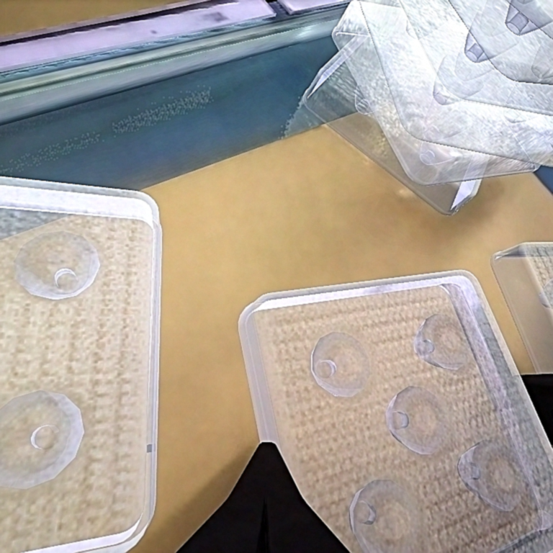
* **Euclidean distance to the clear plastic tray at 387,19 from fingertips:** 0.184 m
* **gripper-closest of the point at 433,230 and the point at 525,195:** the point at 433,230
* **the point at 518,206 left or right of hand:** right
* **distance camera to the point at 518,206:** 0.217 m
* **hand-cam up/down offset from the gripper axis to the point at 518,206:** up: 0.068 m
